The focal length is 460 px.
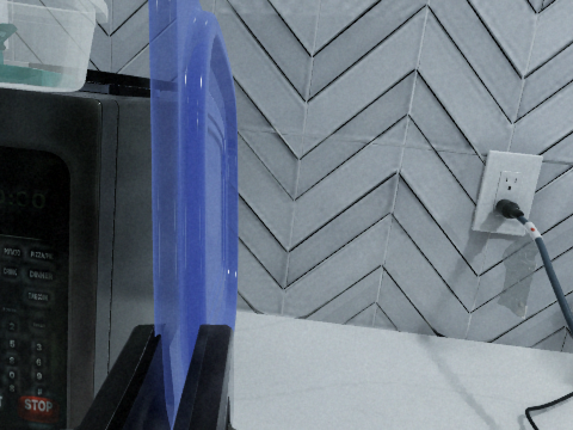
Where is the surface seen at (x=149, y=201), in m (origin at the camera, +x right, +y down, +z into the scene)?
(-0.122, -0.012, 0.408)

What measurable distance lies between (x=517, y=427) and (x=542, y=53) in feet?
1.61

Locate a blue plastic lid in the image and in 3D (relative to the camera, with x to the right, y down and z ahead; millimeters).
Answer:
(184, 219), at (-19, 1, 85)

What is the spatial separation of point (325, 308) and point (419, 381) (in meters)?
0.19

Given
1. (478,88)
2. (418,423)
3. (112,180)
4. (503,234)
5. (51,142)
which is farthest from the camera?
(503,234)

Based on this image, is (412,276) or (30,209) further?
(412,276)

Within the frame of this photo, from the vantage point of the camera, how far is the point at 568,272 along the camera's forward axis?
73.5cm

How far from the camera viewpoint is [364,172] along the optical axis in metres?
0.70

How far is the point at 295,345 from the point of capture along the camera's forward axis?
0.67 metres

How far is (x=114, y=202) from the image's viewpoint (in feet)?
1.03

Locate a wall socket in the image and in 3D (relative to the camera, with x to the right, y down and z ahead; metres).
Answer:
(498, 177), at (0.310, -0.055, 0.698)

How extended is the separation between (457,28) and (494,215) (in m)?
0.28

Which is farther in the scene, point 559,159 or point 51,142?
point 559,159

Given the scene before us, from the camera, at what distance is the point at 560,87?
2.211 feet

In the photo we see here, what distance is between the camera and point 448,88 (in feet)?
2.22

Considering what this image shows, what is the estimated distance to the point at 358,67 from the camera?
0.67 metres

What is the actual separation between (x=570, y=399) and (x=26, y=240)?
67.6cm

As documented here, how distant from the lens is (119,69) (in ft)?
2.22

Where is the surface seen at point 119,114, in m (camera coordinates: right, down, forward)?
(-0.112, -0.068, 0.305)
